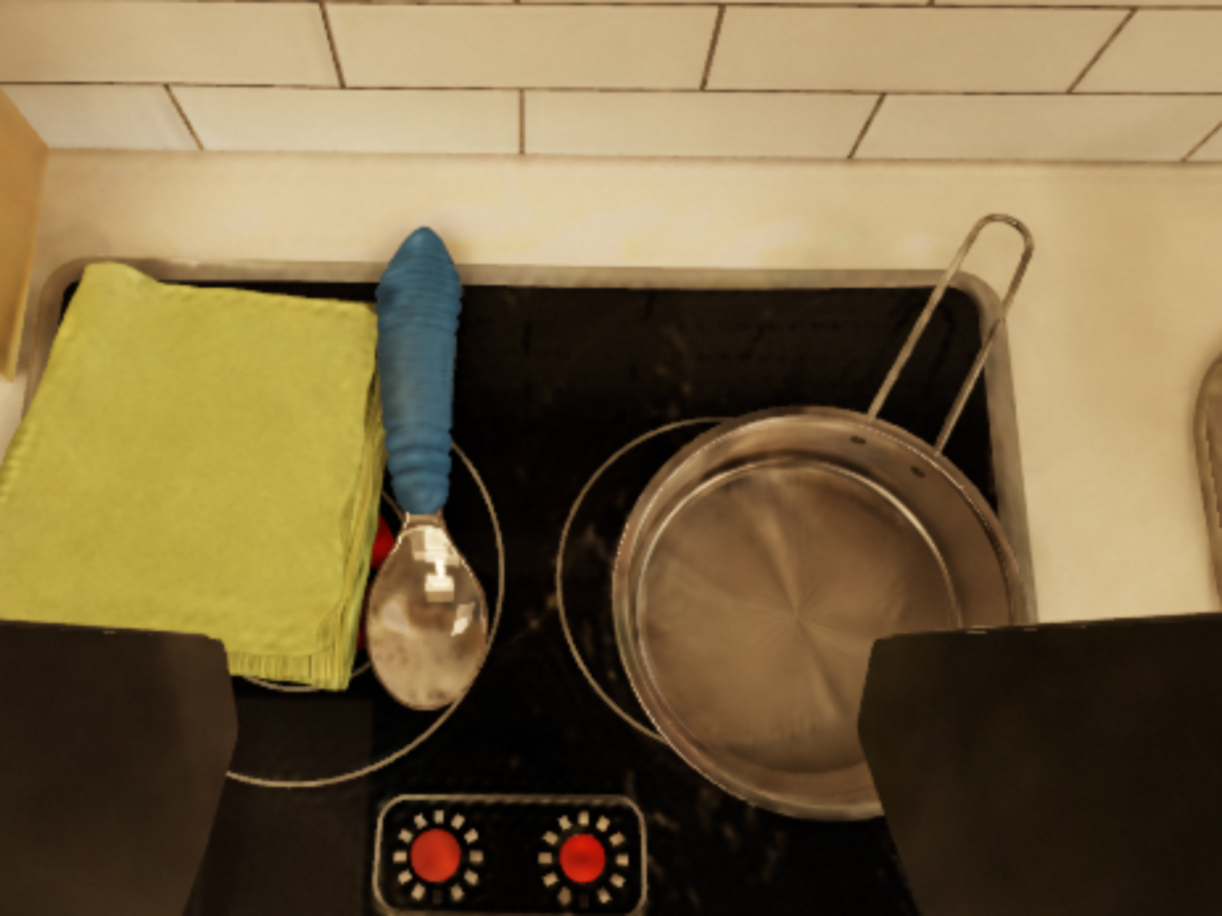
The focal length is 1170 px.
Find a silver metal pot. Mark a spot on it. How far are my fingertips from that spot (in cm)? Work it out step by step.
Where the fingertips would meet: at (547, 680), depth ≈ 10.8 cm
Silver metal pot: at (787, 574), depth ≈ 30.4 cm
Ahead = object depth - fingertip depth = 30.4 - 10.8 = 19.6 cm
Right of the fingertips ≈ 6.7 cm
Down from the fingertips ≈ 1.8 cm
Distance = √(ahead² + right² + down²) = √(19.6² + 6.7² + 1.8²) = 20.8 cm
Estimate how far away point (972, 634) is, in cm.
8.3
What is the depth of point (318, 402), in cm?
31.0
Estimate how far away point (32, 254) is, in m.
0.34
